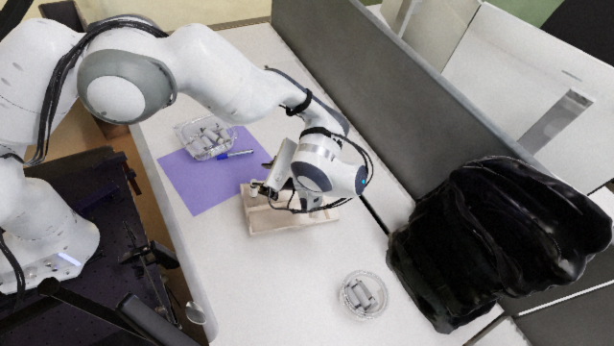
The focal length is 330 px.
Checking: how far is the clear round plastic container located at (345, 308) from the spot at pixel (306, 55) (centimeters)? Roughly is fine.
About 106 cm.
How far are the black backpack located at (458, 258) and the spot at pixel (342, 33) from each other (centimeters)? Roughly is fine.
About 85 cm.
Guess how far the clear round plastic container located at (345, 308) is from the lens. Report lengths in centimeters. Roughly is fine.
Depth: 86 cm.
Where along the depth axis is the spot at pixel (24, 169), counting from the camera (centimeters)? Roughly is fine.
About 98 cm from the camera.
